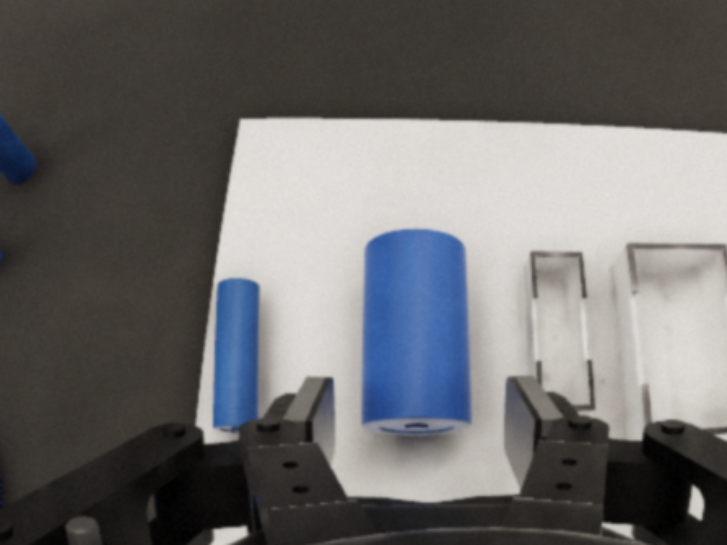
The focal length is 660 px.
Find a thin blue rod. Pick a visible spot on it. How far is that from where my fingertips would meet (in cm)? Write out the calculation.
Where the fingertips would meet: pixel (420, 418), depth ≈ 16.6 cm
Thin blue rod: pixel (230, 365), depth ≈ 19.8 cm
Forward = object depth − fingertip depth = 19.8 − 16.6 = 3.2 cm
Right of the fingertips ≈ -5.9 cm
Down from the fingertips ≈ -0.6 cm
Total distance = √(forward² + right² + down²) = √(3.2² + (-5.9)² + (-0.6)²) = 6.7 cm
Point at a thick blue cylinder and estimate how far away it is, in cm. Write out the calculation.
Pixel: (404, 293)
Edge pixels: (417, 229), (417, 435)
Size in pixels = 435 − 229 = 206 px
Physical size ≈ 6.2 cm
Depth = focal length × physical size ÷ size in pixels = 660 × 6.2 ÷ 206 = 19.9 cm
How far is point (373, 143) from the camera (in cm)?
25.3
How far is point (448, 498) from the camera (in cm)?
19.4
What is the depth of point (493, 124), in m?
0.258
